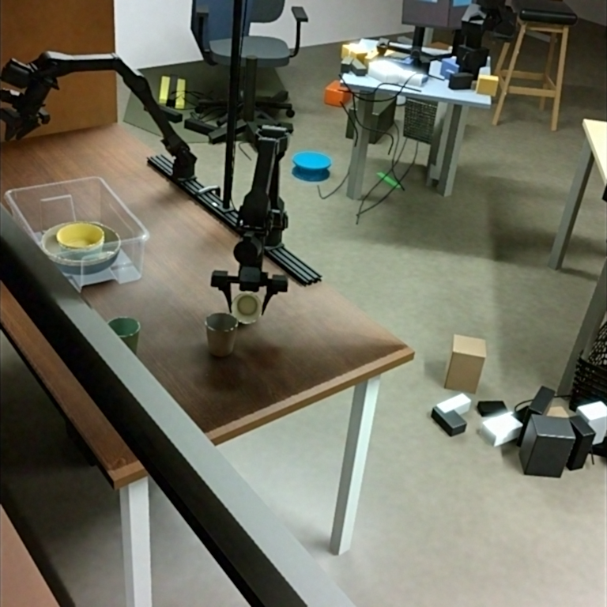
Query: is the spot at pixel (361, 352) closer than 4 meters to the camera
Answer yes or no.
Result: Yes.
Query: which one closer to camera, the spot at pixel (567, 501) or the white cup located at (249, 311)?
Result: white cup located at (249, 311)
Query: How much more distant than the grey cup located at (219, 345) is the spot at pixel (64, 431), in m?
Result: 0.82
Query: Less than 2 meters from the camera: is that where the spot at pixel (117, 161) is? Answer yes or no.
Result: No.
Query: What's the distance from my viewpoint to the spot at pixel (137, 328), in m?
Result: 1.84
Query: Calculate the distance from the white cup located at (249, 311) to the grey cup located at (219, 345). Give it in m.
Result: 0.20
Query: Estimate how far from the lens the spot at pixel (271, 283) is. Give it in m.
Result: 1.95
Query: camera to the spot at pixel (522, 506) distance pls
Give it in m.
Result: 2.58
